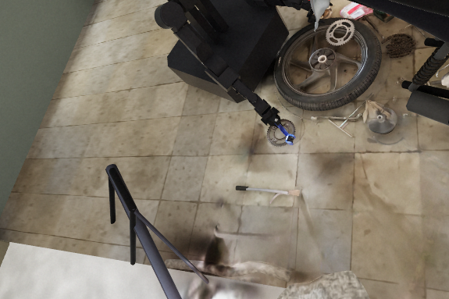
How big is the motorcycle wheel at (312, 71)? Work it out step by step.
Actual size: about 59.1 cm
Edges: (277, 89), (377, 39)
Size in pixels = sqrt((377 - 277)^2 + (89 - 39)^2) = 112 px
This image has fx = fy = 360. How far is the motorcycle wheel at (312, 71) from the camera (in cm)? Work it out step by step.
Distance = focal length * actual size / size in pixels = 360 * 59.1 / 112 = 190.0 cm
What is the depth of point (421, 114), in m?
1.37
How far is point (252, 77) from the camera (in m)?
2.11
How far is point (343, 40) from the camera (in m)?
1.99
